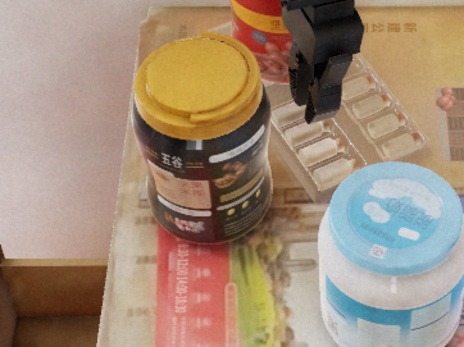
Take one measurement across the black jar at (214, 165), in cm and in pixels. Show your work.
Actual size ≈ 12.3 cm
Endpoints: (147, 174), (267, 158)
Size in the image = √((267 - 147)² + (174 - 158)²) = 121 px
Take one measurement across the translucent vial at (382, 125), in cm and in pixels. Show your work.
Actual size ≈ 4.2 cm
Endpoints: (369, 131), (403, 117)
Size in the image = √((403 - 369)² + (131 - 117)²) = 37 px
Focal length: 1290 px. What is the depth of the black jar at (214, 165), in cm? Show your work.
Distance from the camera = focal length × actual size / size in the image = 1290 × 12.3 / 121 = 131.1 cm
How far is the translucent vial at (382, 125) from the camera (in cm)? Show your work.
Distance from the camera = focal length × actual size / size in the image = 1290 × 4.2 / 37 = 146.4 cm
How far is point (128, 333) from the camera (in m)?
1.295
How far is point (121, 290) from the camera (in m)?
1.330
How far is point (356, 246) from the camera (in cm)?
116.4
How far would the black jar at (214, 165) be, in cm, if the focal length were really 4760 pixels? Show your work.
Distance from the camera = focal length × actual size / size in the image = 4760 × 12.3 / 121 = 483.9 cm
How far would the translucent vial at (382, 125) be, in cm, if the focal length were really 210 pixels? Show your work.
Distance from the camera = focal length × actual size / size in the image = 210 × 4.2 / 37 = 23.8 cm
